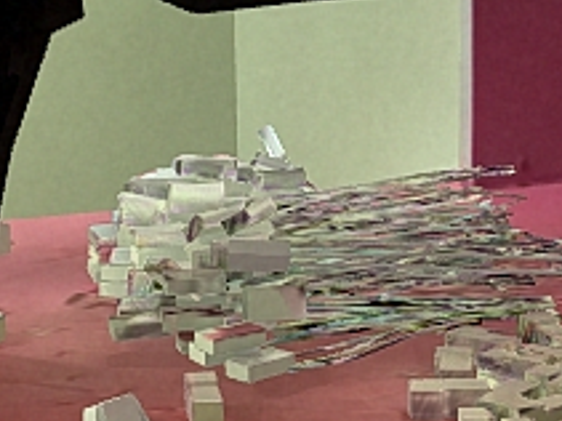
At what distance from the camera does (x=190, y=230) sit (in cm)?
77.9

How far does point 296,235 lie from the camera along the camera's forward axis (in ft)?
2.732

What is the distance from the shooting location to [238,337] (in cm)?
70.0

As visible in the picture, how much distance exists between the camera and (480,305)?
2.515 ft

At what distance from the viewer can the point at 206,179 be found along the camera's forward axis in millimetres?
839

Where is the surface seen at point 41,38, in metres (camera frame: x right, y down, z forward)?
(-0.075, -0.054, 0.682)

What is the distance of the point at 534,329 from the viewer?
732 millimetres

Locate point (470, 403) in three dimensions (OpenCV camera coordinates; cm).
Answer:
(5.8, 5.9, 67.0)

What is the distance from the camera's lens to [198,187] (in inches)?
31.59

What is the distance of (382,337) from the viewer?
28.92 inches

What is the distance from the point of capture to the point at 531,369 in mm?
680

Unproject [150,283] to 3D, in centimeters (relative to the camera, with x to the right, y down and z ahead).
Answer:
(-4.7, 2.6, 78.0)
